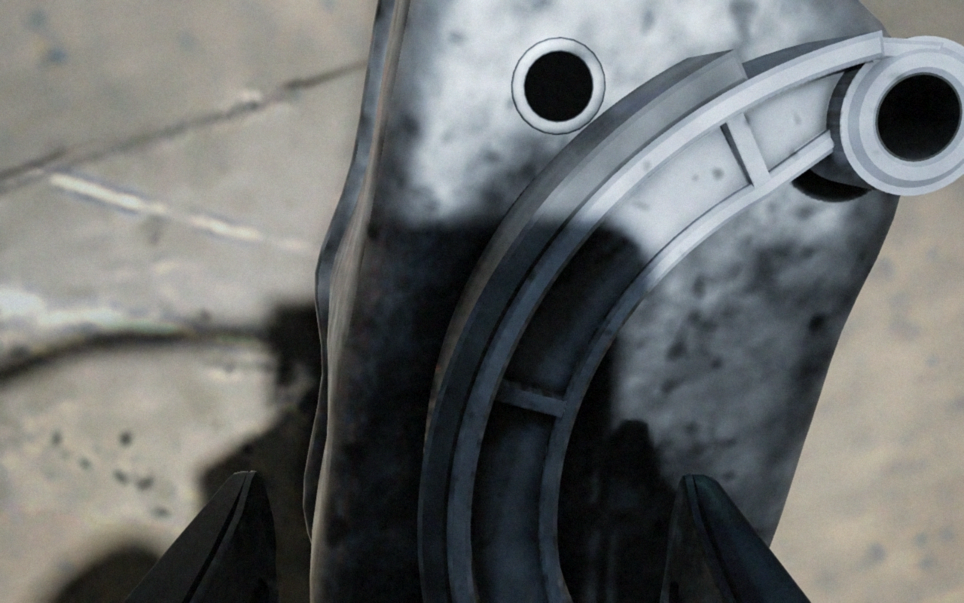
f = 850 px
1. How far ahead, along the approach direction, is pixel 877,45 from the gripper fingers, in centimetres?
3.2 cm
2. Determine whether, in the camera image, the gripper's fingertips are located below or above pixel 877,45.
below
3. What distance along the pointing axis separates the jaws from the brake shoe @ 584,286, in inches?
1.0 in
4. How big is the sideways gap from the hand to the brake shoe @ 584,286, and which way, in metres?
right: 0.016 m
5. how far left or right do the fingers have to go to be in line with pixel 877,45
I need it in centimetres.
right: 4.9 cm
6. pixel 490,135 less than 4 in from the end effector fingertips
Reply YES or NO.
YES
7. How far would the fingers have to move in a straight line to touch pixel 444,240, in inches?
1.7 in
